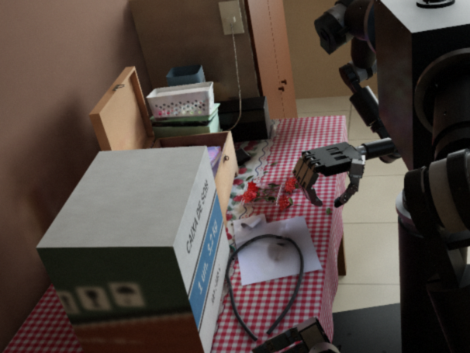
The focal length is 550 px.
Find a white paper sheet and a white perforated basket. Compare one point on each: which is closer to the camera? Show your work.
White paper sheet: at (260, 268), depth: about 146.5 cm
White perforated basket: at (201, 95), depth: about 182.4 cm
Compare the depths: 146.5 < 182.4
Closer: white paper sheet
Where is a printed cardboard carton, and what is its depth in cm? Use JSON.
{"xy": [164, 209], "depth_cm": 116.5}
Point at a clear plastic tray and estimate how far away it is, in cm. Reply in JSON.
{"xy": [261, 202], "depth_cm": 173.6}
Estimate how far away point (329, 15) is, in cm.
139.9
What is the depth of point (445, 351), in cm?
139.1
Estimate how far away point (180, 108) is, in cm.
185.1
